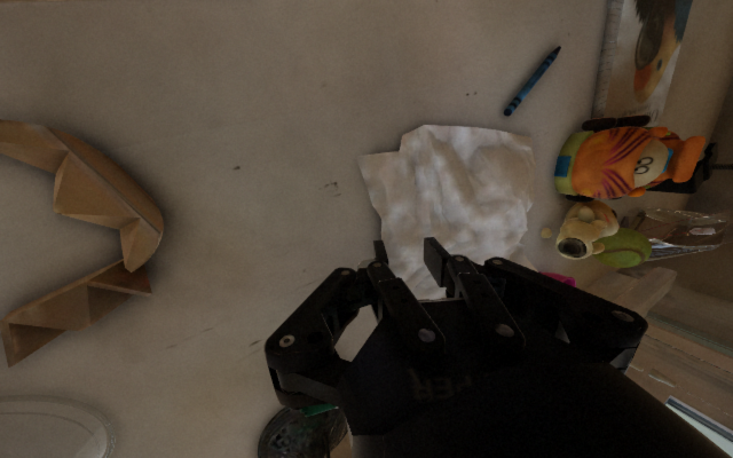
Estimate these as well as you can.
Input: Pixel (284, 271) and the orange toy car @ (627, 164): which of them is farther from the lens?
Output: the orange toy car @ (627, 164)
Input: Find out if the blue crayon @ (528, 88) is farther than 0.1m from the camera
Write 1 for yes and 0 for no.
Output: 1
